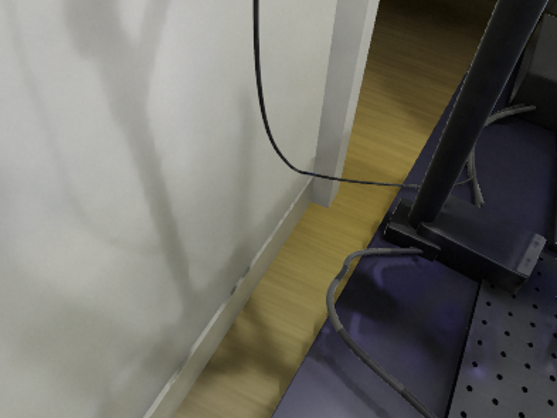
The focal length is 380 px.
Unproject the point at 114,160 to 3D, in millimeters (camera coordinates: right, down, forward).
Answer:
(-198, -60, 524)

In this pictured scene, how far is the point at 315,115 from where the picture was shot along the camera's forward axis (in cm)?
119.0

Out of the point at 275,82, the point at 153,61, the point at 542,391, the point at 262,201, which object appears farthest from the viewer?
the point at 262,201

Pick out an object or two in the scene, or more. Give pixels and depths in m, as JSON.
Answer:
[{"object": "black rectangular block", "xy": [474, 248], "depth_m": 0.398}]

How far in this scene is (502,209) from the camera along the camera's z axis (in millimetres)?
501

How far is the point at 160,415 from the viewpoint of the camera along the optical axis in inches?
38.77

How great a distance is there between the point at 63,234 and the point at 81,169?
82 millimetres

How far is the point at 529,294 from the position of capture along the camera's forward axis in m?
0.396

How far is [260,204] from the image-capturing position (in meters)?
1.062

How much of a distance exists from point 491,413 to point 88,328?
1.811 feet

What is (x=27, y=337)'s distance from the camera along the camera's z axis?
52.0 cm

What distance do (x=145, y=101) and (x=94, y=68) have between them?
0.287 ft

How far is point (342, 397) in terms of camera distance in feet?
1.116

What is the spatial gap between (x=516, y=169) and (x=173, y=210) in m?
0.576

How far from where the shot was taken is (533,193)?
524 millimetres

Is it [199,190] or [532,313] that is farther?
[199,190]

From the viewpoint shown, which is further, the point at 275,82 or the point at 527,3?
the point at 275,82

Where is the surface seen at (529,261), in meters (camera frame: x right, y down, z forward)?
(0.284, 0.059, 0.387)
